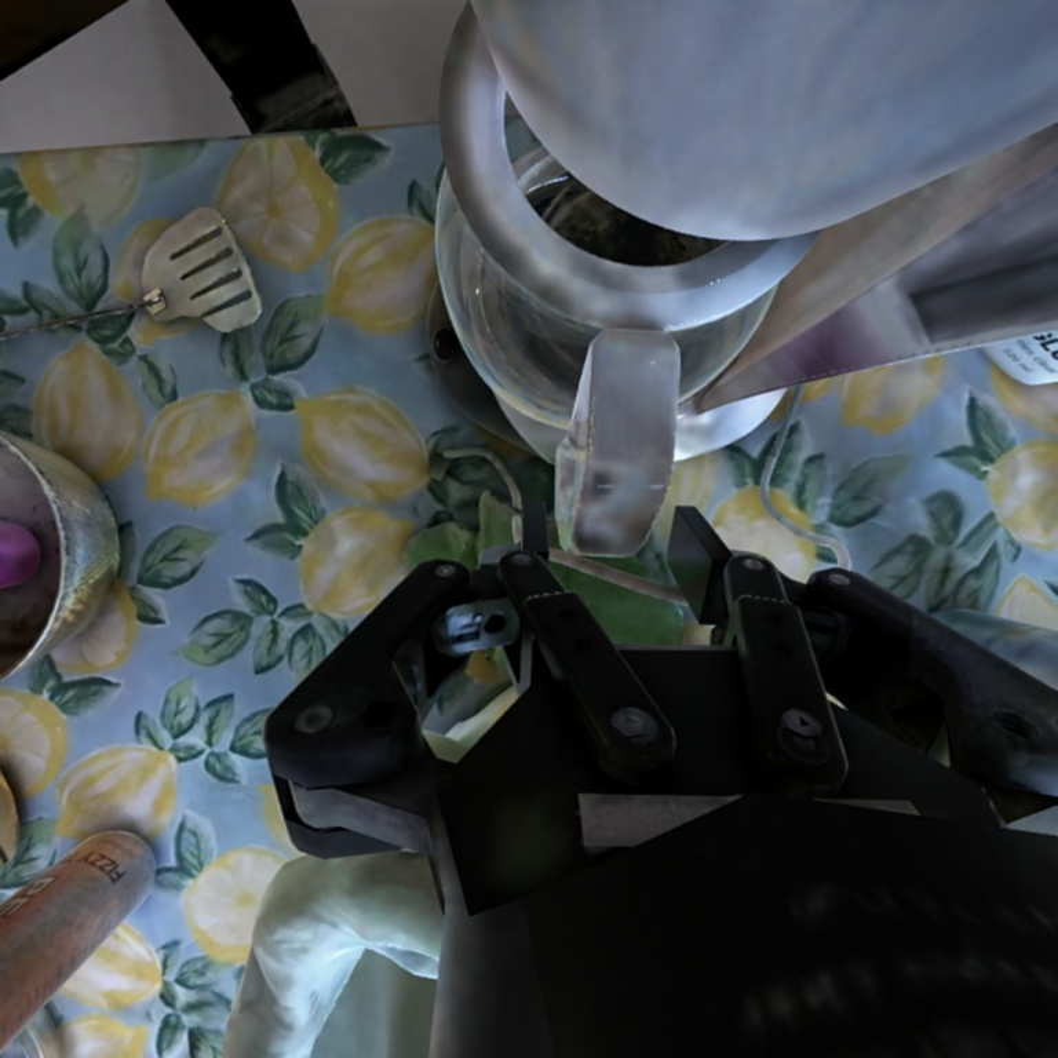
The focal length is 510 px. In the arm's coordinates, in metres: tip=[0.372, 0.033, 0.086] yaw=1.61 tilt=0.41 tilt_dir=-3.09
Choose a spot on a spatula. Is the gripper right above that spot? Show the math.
Spatula: at (159, 270)
Going straight down, the gripper lands at: (579, 520)
Error right in the picture ≈ -0.253 m
Error up in the picture ≈ 0.146 m
Picture right, in the arm's axes = (cos(yaw), sin(yaw)) = (cos(1.61), sin(1.61)) = (-0.039, 0.999)
Picture up, in the arm's axes = (-sin(yaw), cos(yaw)) = (-0.999, -0.039)
Move = error right * picture right + error up * picture up = -0.253 * (-0.039, 0.999) + 0.146 * (-0.999, -0.039) = (-0.136, -0.258) m
New position = tip + move = (0.372, 0.033) + (-0.136, -0.258) = (0.236, -0.225) m
Distance to move = sqrt((-0.136)^2 + (-0.258)^2) = 0.292 m
Lined up (within 0.02 m)? 0.292 >= 0.02, so no
